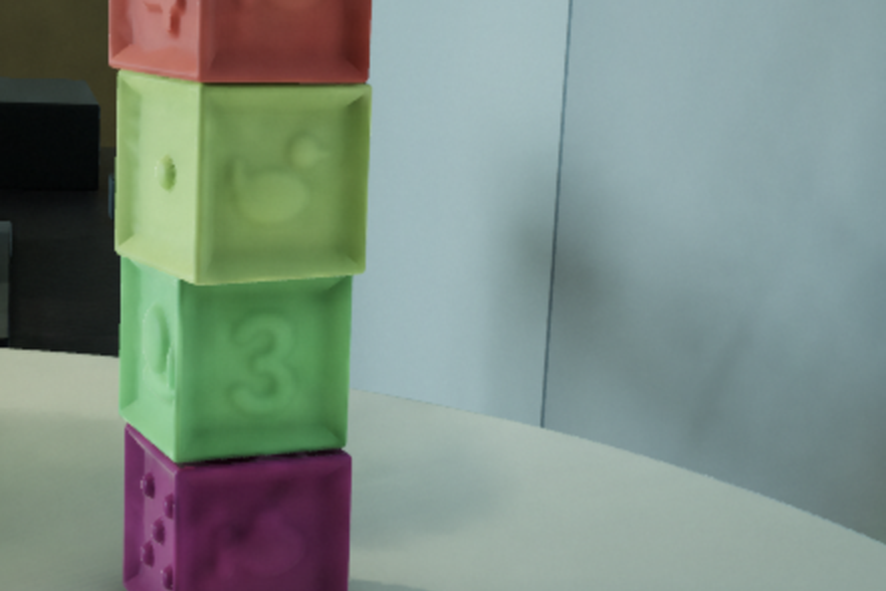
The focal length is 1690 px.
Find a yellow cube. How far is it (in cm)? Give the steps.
Location: (274, 202)
Edges: (116, 176), (367, 185)
Size in pixels = √((367 − 116)² + (185 − 176)²) = 251 px
Actual size ≈ 7.4 cm
Distance from the camera = focal length × actual size / size in pixels = 1690 × 7.4 / 251 = 49.8 cm
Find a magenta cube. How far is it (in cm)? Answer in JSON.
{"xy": [264, 565], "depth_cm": 48.9}
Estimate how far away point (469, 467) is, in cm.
67.8
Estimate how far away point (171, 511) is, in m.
0.49
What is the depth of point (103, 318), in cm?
112.6
